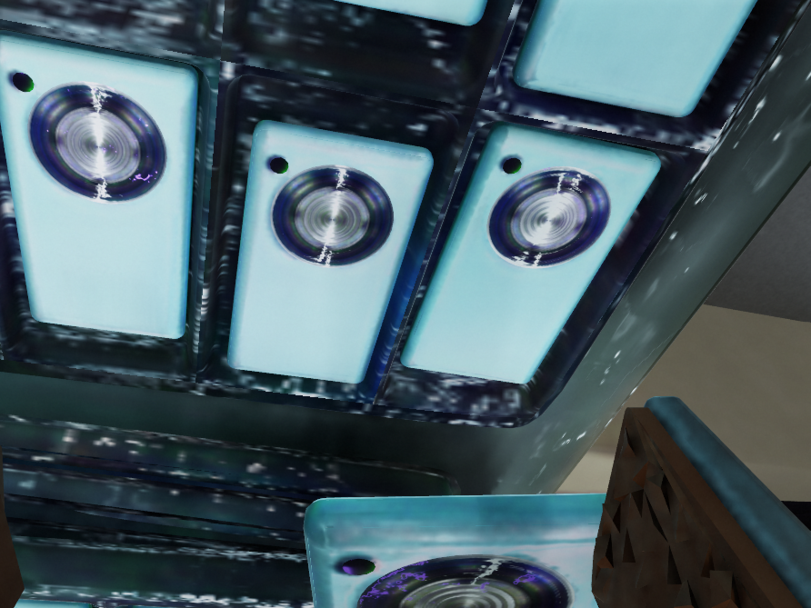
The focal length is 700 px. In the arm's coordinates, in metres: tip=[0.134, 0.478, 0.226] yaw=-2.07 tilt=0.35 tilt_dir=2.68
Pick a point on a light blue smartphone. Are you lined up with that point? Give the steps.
Light blue smartphone: at (61, 143)
Where the gripper would land: (318, 4)
Offset right in the picture ≈ -0.076 m
Offset up in the picture ≈ -0.036 m
Picture right, in the arm's axes = (cos(yaw), sin(yaw)) = (cos(-2.07), sin(-2.07)) = (-0.479, -0.878)
Picture up, in the arm's axes = (-sin(yaw), cos(yaw)) = (0.878, -0.479)
Move = offset right · picture right + offset up · picture up = -0.076 · (-0.479, -0.878) + (-0.036) · (0.878, -0.479) = (0.005, 0.084) m
Goal = tip + move = (0.134, 0.478) + (0.005, 0.084) = (0.139, 0.562) m
Distance to move = √(0.005² + 0.084²) = 0.084 m
Lined up (within 0.02 m)? 0.084 ≥ 0.02, so no
